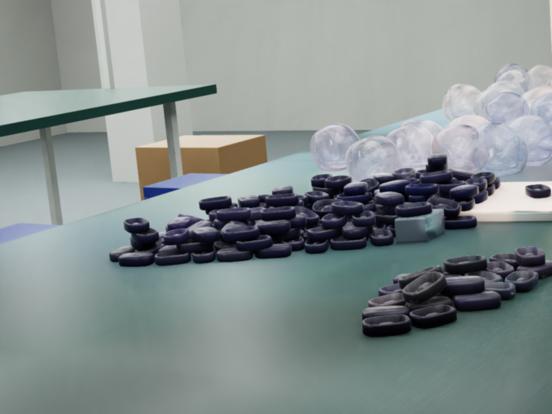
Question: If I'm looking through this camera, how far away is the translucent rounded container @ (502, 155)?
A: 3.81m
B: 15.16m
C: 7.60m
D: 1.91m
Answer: D

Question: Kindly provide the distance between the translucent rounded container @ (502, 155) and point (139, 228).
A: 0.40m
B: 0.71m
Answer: B

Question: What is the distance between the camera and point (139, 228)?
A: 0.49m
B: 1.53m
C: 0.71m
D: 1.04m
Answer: B

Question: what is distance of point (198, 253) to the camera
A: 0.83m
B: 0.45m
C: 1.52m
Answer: C

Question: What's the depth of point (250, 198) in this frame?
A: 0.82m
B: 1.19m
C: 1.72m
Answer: C

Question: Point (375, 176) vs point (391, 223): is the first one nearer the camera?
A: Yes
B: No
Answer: B

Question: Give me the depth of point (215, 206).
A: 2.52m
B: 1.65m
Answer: B

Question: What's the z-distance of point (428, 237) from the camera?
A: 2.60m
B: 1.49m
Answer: B

